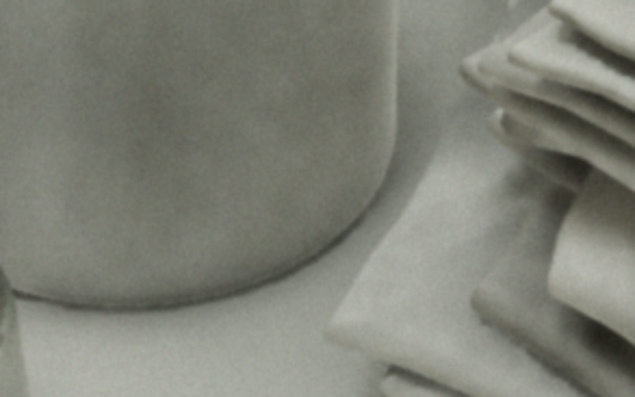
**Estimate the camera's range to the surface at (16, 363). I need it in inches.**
14.2 inches

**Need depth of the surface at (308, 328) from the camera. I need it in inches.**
16.7 inches

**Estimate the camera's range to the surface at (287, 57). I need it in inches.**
15.9 inches

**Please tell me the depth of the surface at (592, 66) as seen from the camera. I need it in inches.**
13.2 inches

